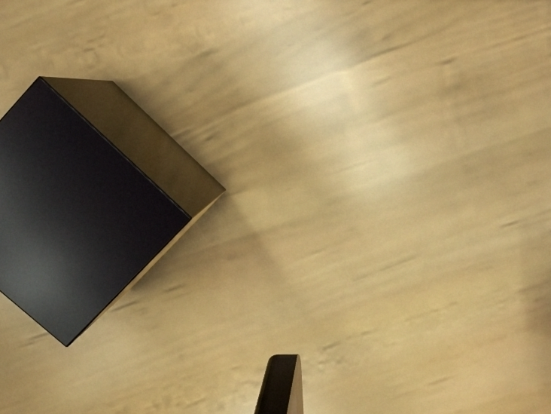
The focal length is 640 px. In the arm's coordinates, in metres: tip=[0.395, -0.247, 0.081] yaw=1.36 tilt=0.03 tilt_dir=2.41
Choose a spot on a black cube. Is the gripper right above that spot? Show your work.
Black cube: at (41, 191)
Where the gripper would land: (416, 244)
Gap right in the picture ≈ -0.133 m
Gap up in the picture ≈ 0.037 m
Picture right, in the arm's axes = (cos(yaw), sin(yaw)) = (cos(1.36), sin(1.36)) = (0.209, 0.978)
Picture up, in the arm's axes = (-sin(yaw), cos(yaw)) = (-0.978, 0.209)
Move = gap right × picture right + gap up × picture up = -0.133 × (0.209, 0.978) + 0.037 × (-0.978, 0.209) = (-0.064, -0.122) m
New position = tip + move = (0.395, -0.247) + (-0.064, -0.122) = (0.331, -0.369) m
Length of the move = √((-0.064)² + (-0.122)²) = 0.138 m
Lined up (within 0.02 m)? 0.138 ≥ 0.02, so no
